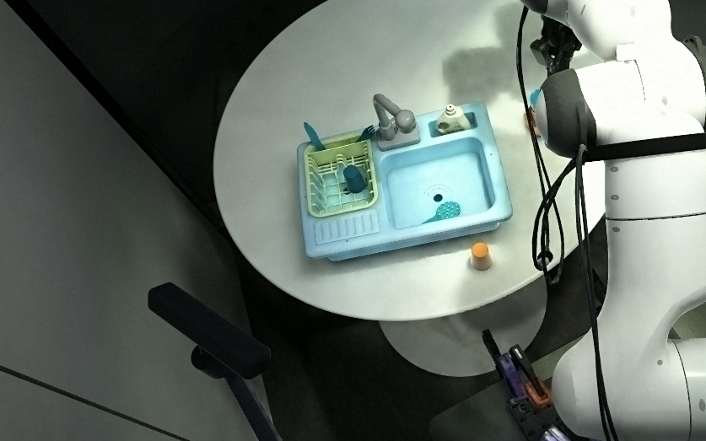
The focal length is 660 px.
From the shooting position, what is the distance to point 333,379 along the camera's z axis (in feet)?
7.661

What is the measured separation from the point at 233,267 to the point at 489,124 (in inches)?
61.14

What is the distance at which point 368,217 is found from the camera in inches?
49.09

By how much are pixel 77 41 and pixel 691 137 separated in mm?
1776

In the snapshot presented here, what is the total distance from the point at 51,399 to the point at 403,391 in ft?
4.470

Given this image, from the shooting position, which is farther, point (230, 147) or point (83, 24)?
point (83, 24)

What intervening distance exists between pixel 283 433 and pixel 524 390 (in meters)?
1.373

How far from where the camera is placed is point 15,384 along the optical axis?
1039 mm

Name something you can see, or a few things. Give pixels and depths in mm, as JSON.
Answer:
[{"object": "yellow green dish rack", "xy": [336, 153], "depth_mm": 1350}, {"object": "cream detergent bottle", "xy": [456, 119], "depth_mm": 1269}, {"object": "blue toy sink", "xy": [459, 167], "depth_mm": 1321}]

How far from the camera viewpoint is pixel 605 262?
2300mm

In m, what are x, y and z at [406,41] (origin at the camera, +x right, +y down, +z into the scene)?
(0.125, -0.422, 1.560)

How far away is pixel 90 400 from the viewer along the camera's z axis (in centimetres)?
123.4

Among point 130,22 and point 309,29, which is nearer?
point 309,29

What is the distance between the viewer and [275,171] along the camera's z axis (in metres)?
1.476

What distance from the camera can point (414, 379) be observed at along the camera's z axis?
226.7cm

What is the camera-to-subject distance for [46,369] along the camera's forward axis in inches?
44.70

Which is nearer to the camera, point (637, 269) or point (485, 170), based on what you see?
point (637, 269)

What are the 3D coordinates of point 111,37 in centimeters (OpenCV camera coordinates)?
(-72.6, -55.1, 196.0)
